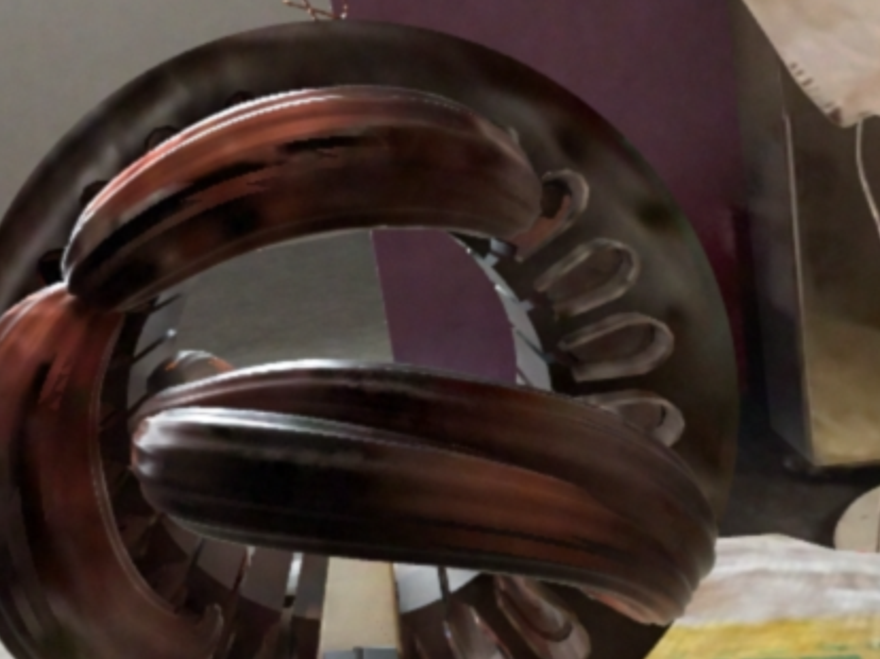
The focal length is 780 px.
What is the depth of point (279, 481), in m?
0.093
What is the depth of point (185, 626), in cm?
14.7
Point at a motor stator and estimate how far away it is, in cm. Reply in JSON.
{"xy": [509, 594], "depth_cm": 15.2}
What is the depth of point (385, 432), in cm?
9.9
